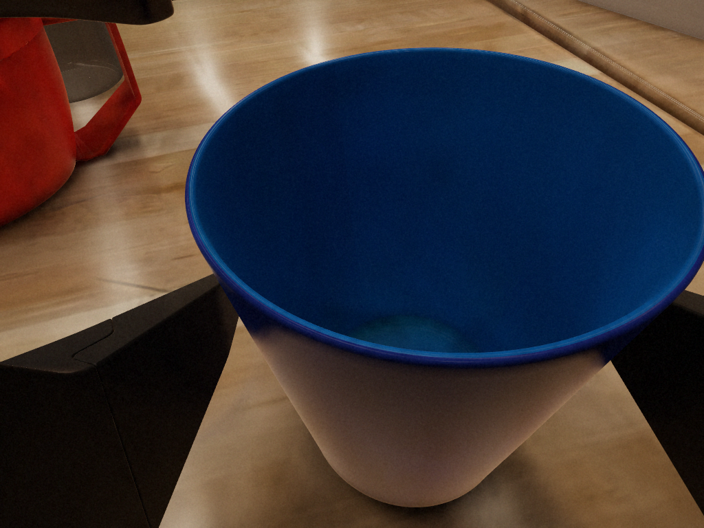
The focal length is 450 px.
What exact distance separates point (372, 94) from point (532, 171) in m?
0.042

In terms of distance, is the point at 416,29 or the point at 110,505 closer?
the point at 110,505

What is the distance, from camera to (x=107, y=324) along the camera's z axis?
7.7cm

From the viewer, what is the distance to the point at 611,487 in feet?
0.415

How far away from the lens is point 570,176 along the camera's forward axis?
0.098 metres

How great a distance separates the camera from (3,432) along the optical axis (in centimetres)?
4.9

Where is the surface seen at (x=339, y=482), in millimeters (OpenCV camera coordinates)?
(-4, 63, 130)

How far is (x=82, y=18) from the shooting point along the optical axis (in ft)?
0.542

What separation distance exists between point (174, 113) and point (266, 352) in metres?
0.258

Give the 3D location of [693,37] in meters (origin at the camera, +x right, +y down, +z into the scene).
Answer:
(0.251, -0.167, 0.328)

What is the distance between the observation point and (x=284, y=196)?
108 mm

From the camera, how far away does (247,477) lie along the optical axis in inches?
5.19

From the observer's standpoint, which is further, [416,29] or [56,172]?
[416,29]

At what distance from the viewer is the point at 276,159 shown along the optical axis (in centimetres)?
10.2

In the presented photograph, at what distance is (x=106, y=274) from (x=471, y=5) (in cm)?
37.5

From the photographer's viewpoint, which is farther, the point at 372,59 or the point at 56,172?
the point at 56,172

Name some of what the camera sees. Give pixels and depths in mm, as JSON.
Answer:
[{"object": "blue cup", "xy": [322, 203], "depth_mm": 119}]
